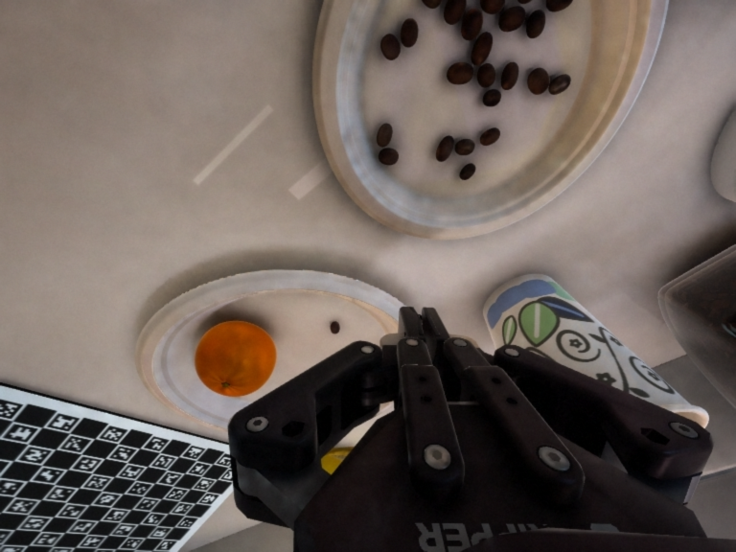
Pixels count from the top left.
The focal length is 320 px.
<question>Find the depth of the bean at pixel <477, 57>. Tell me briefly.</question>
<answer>Close to 13.9 centimetres.</answer>
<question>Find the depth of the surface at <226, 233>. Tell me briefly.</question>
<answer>Close to 18.8 centimetres.</answer>
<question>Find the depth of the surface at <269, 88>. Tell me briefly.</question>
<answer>Close to 14.3 centimetres.</answer>
